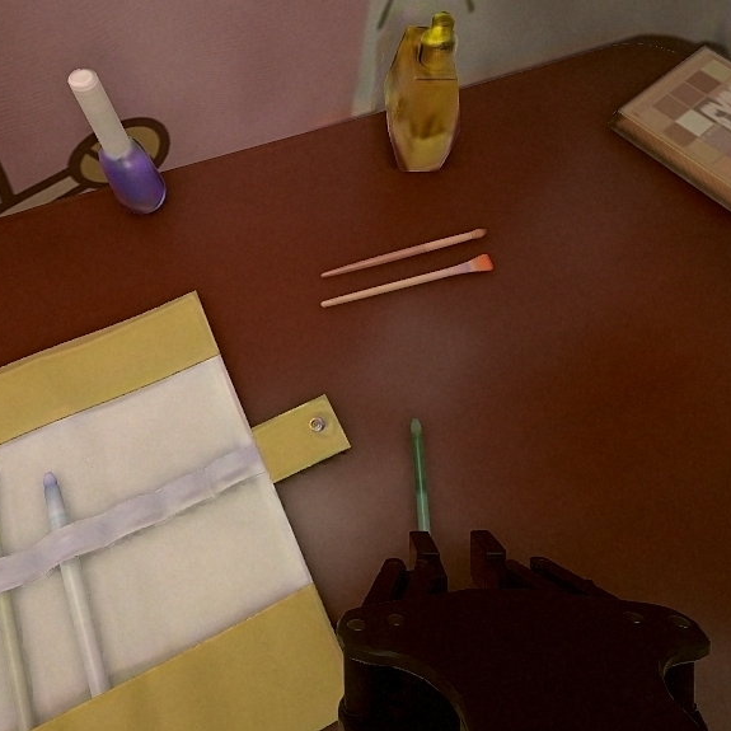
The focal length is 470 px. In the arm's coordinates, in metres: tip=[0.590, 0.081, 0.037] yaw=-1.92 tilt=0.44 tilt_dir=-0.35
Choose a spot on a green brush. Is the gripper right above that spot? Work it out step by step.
Green brush: pixel (417, 431)
Where the gripper would land: (429, 553)
Gap right in the picture ≈ 0.000 m
Gap up in the picture ≈ 0.059 m
Picture right, in the arm's axes = (cos(yaw), sin(yaw)) = (cos(-1.92), sin(-1.92)) = (-0.342, -0.940)
Picture up, in the arm's axes = (-sin(yaw), cos(yaw)) = (0.940, -0.342)
Move = gap right · picture right + gap up · picture up = 0.000 · (-0.342, -0.940) + 0.059 · (0.940, -0.342) = (0.055, -0.020) m
Goal = tip + move = (0.590, 0.081) + (0.055, -0.020) = (0.645, 0.061) m
Distance to move = √(0.055² + (-0.020)²) = 0.059 m
Lined up (within 0.02 m)? 0.059 ≥ 0.02, so no
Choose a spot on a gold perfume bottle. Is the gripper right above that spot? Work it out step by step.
Gold perfume bottle: pixel (417, 104)
Where the gripper would land: (429, 553)
Gap right in the picture ≈ 0.006 m (measured parallel to the ground, though from here the point appears left of the landing spot)
Gap up in the picture ≈ 0.241 m
Picture right, in the arm's axes = (cos(yaw), sin(yaw)) = (cos(-1.92), sin(-1.92)) = (-0.342, -0.940)
Picture up, in the arm's axes = (-sin(yaw), cos(yaw)) = (0.940, -0.342)
Move = gap right · picture right + gap up · picture up = 0.006 · (-0.342, -0.940) + 0.241 · (0.940, -0.342) = (0.224, -0.088) m
Goal = tip + move = (0.590, 0.081) + (0.224, -0.088) = (0.814, -0.007) m
Distance to move = √(0.224² + (-0.088)²) = 0.241 m
Lined up (within 0.02 m)? 0.241 ≥ 0.02, so no
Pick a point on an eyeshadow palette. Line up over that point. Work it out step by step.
Eyeshadow palette: pixel (724, 125)
Where the gripper would land: (429, 553)
Gap right in the picture ≈ 0.217 m
Gap up in the picture ≈ 0.262 m
Picture right, in the arm's axes = (cos(yaw), sin(yaw)) = (cos(-1.92), sin(-1.92)) = (-0.342, -0.940)
Picture up, in the arm's axes = (-sin(yaw), cos(yaw)) = (0.940, -0.342)
Move = gap right · picture right + gap up · picture up = 0.217 · (-0.342, -0.940) + 0.262 · (0.940, -0.342) = (0.172, -0.294) m
Goal = tip + move = (0.590, 0.081) + (0.172, -0.294) = (0.762, -0.213) m
Distance to move = √(0.172² + (-0.294)²) = 0.341 m
Lined up before the move (within 0.02 m)? 0.341 ≥ 0.02, so no
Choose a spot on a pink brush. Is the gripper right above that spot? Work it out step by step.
Pink brush: pixel (411, 252)
Where the gripper would land: (429, 553)
Gap right in the picture ≈ 0.005 m (measured parallel to the ground, though from here the point appears left of the landing spot)
Gap up in the picture ≈ 0.171 m
Picture right, in the arm's axes = (cos(yaw), sin(yaw)) = (cos(-1.92), sin(-1.92)) = (-0.342, -0.940)
Picture up, in the arm's axes = (-sin(yaw), cos(yaw)) = (0.940, -0.342)
Move = gap right · picture right + gap up · picture up = 0.005 · (-0.342, -0.940) + 0.171 · (0.940, -0.342) = (0.159, -0.063) m
Goal = tip + move = (0.590, 0.081) + (0.159, -0.063) = (0.749, 0.018) m
Distance to move = √(0.159² + (-0.063)²) = 0.171 m
Lined up (within 0.02 m)? 0.171 ≥ 0.02, so no
